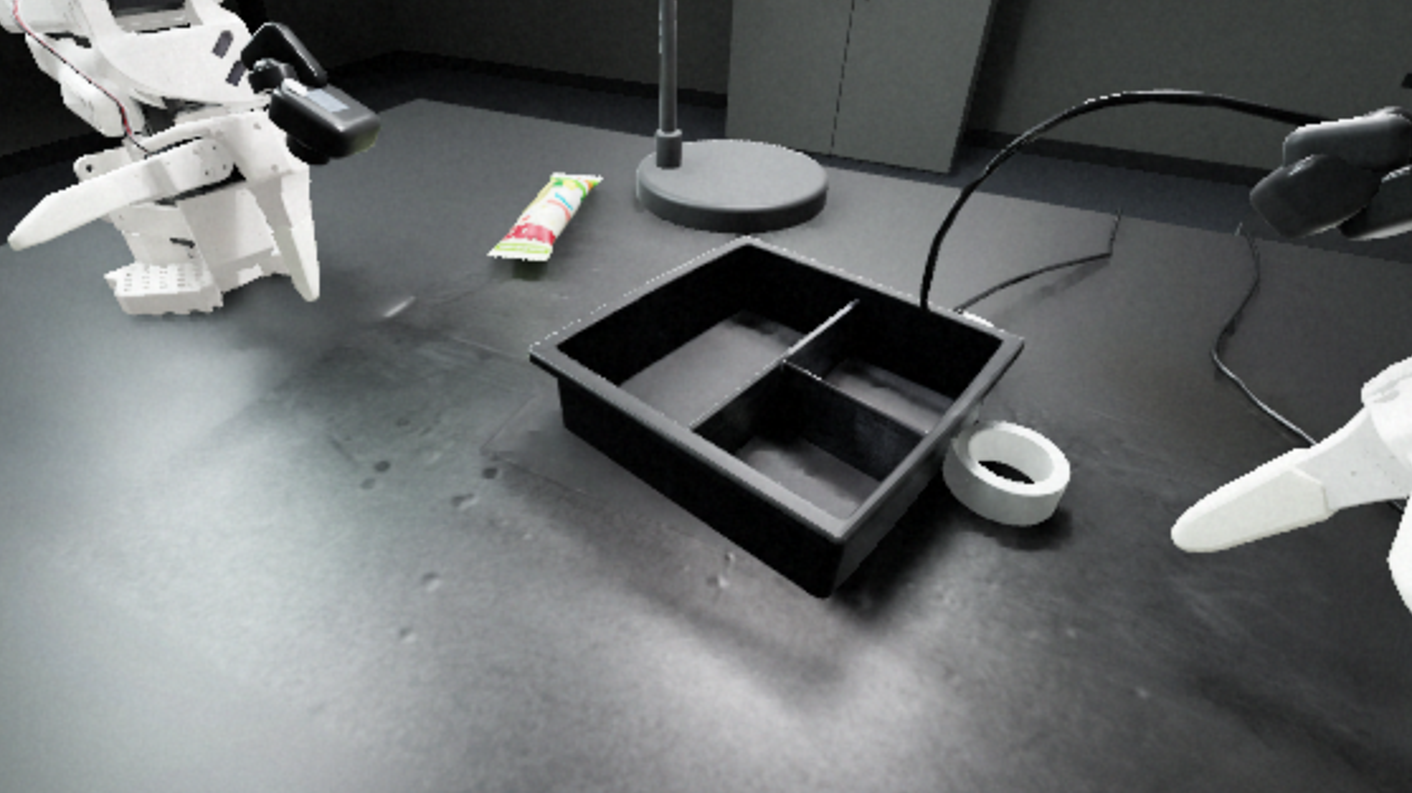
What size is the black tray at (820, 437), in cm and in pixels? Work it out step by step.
Real size ≈ 17.0 cm
Opposite edges: (646, 283), (932, 478)
Size in the image = sqrt((932 - 646)^2 + (478 - 283)^2) = 346 px
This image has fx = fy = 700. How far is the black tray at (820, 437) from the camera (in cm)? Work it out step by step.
Distance = focal length * real size / size in the image = 700 * 17.0 / 346 = 34.4 cm
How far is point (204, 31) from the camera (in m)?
0.345
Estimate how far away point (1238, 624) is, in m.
0.266
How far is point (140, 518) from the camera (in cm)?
29.9
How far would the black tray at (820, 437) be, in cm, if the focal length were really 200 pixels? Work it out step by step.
Distance = focal length * real size / size in the image = 200 * 17.0 / 346 = 9.8 cm
